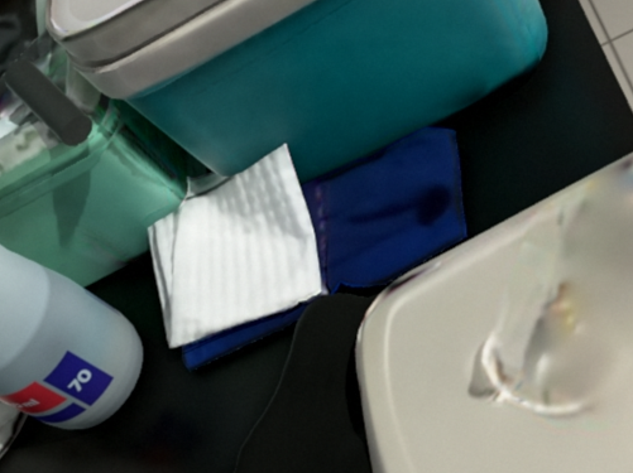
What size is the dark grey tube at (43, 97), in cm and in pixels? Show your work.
Physical size ≈ 6.3 cm
Endpoints: (11, 65), (85, 139)
Apparent size = √((85 − 11)² + (139 − 65)²) = 105 px
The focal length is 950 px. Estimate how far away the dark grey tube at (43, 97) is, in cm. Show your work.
Distance = focal length × physical size ÷ apparent size = 950 × 6.3 ÷ 105 = 57.0 cm
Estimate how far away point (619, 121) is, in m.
0.53
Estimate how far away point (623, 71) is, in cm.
145.2
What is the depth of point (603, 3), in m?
1.54
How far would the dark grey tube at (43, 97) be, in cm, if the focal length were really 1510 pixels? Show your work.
Distance = focal length × physical size ÷ apparent size = 1510 × 6.3 ÷ 105 = 90.6 cm
